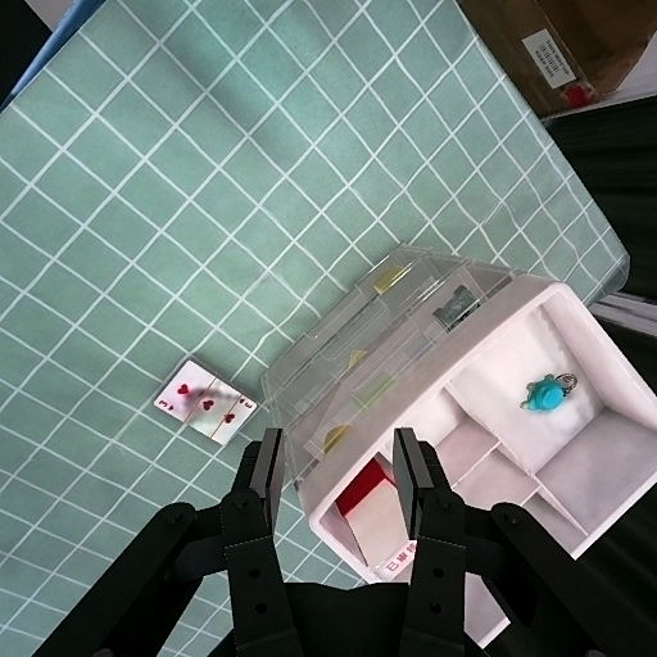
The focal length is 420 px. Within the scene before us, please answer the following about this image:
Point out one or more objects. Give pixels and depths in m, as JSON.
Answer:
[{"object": "turquoise turtle-like trinket", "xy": [552, 395], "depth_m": 0.295}]

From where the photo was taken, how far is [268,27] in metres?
0.35

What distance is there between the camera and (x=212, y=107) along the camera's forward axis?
0.36 metres

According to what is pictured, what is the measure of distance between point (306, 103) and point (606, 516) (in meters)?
0.40

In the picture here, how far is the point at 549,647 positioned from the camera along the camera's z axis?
0.10 m

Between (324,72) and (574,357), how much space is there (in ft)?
1.03

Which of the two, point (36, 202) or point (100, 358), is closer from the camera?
point (36, 202)

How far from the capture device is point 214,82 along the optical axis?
0.35 m

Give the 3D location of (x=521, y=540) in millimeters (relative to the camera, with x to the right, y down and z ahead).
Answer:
(52, 57, 114)

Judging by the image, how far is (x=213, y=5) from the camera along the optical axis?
339 mm

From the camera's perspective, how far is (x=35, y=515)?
1.358 ft

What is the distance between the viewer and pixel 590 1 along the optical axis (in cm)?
95.7

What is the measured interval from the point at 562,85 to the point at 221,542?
0.98 meters

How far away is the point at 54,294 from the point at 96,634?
13.56 inches

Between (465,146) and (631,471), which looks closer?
(631,471)

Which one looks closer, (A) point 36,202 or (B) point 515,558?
(B) point 515,558

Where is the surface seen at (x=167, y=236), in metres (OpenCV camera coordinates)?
(-0.143, -0.082, 0.377)

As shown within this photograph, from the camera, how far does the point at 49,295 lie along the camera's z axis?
14.31 inches
